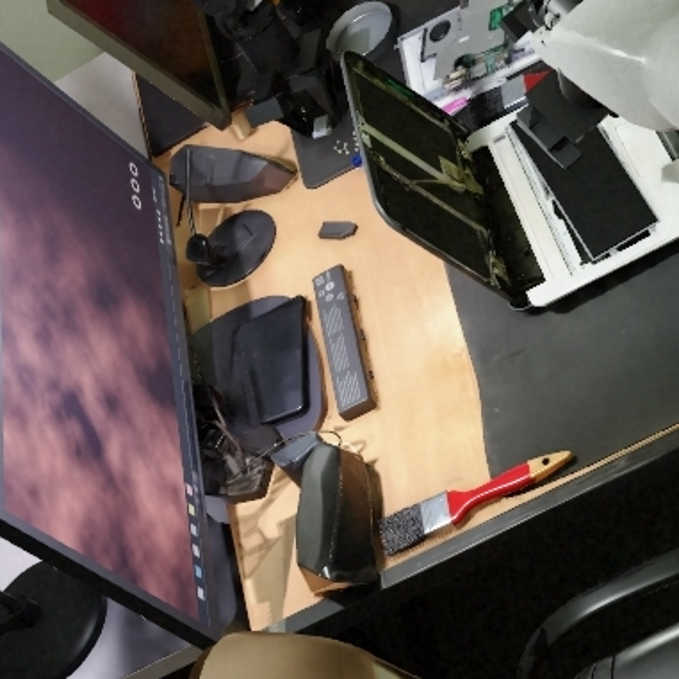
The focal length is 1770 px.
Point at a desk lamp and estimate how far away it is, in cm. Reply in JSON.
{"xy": [72, 617], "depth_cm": 185.3}
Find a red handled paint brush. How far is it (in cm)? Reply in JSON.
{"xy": [409, 526], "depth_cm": 163.0}
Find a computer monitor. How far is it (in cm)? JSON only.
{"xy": [109, 309], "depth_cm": 173.7}
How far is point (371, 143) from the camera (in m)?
1.694
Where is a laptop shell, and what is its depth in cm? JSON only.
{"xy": [428, 171], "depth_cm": 175.0}
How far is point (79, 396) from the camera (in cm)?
160.5
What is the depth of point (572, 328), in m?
1.675
